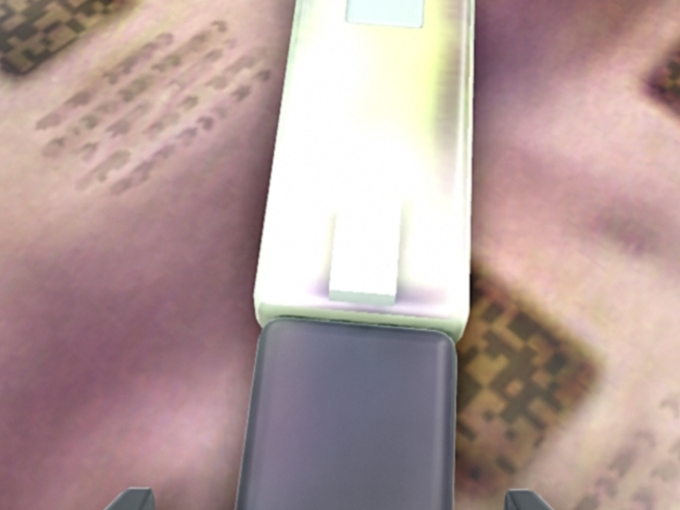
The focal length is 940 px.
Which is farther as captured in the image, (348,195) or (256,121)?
(256,121)

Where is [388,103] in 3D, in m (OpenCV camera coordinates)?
(0.007, -0.021, 0.131)

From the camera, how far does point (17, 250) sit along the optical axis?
131mm

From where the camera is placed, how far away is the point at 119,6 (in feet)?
0.503

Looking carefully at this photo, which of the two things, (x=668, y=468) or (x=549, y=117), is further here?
(x=549, y=117)

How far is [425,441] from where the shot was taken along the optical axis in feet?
0.353

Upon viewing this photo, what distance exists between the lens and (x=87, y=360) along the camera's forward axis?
0.123 metres

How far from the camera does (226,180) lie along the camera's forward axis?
13.7 cm

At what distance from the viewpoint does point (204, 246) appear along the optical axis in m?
0.132

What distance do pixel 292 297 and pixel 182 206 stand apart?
1.08 inches

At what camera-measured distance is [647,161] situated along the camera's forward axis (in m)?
0.140

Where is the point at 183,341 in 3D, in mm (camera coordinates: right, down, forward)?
(-21, 11, 124)

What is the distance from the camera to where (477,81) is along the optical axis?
0.147 meters

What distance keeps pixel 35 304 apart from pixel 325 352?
0.042 metres

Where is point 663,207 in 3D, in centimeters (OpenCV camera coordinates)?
(4.7, -0.7, 13.6)

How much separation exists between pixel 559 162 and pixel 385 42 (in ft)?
0.103

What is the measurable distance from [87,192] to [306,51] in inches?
1.47

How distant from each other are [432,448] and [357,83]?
5.3cm

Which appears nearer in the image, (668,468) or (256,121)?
(668,468)

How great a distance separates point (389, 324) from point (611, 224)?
0.129 feet

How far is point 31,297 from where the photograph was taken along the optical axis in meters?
0.127
